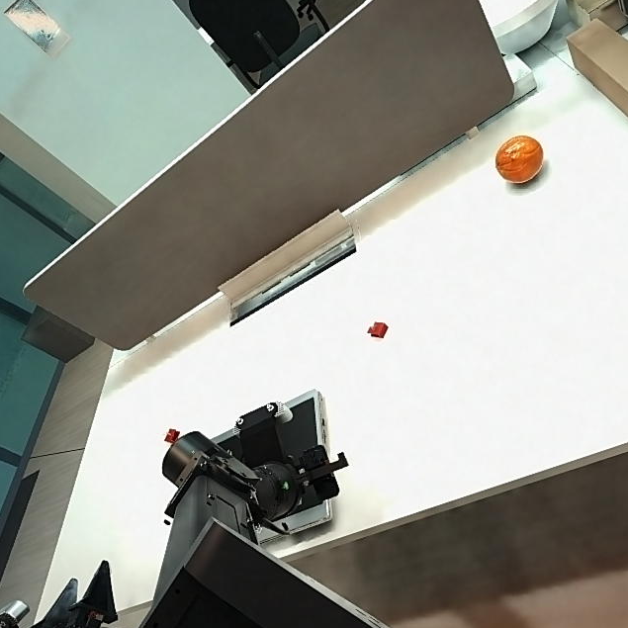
1. Checking: how far is the orange fruit at <519, 148> from my camera right now? Tell me briefly.
About 31.2 inches from the camera.
2. Checking: how far is the surface at <615, 551> from my camera right now? Tell me briefly.
About 42.8 inches from the camera.
3. Checking: how far is the surface at <329, 221> from my camera right now? Tell me briefly.
About 42.6 inches from the camera.
4. Checking: how far is the surface at <112, 575> from my camera right now? Tell me briefly.
About 36.8 inches from the camera.
5. Checking: how far is the surface at <127, 343> from my camera right now? Tell me briefly.
About 54.3 inches from the camera.
6. Checking: how far is the surface at <403, 283> from my camera right now? Tell me briefly.
About 35.0 inches from the camera.
7. Need depth of the surface at <179, 189> from the camera. Tell me briefly.
The camera is 40.8 inches from the surface at <179, 189>.
